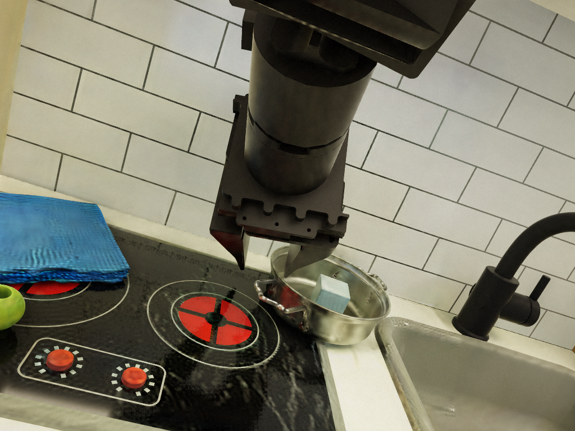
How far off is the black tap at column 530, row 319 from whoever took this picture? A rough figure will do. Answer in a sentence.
The distance from the camera to the black tap at column 530, row 319 is 43 centimeters.
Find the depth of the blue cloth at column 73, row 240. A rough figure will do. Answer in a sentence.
The blue cloth at column 73, row 240 is at a depth of 32 centimeters.
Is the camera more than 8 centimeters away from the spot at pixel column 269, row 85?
yes
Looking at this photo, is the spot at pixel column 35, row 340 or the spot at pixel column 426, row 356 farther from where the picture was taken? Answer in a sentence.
Looking at the spot at pixel column 35, row 340 and the spot at pixel column 426, row 356, the one further back is the spot at pixel column 426, row 356.
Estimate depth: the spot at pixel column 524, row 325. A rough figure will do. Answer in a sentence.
From where the picture was taken, the spot at pixel column 524, row 325 is about 44 centimeters away.
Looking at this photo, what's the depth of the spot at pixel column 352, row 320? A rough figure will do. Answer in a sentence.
The spot at pixel column 352, row 320 lies at roughly 32 centimeters from the camera.
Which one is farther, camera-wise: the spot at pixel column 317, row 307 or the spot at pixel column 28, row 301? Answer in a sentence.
Of the spot at pixel column 317, row 307 and the spot at pixel column 28, row 301, the more distant from the viewpoint is the spot at pixel column 317, row 307.
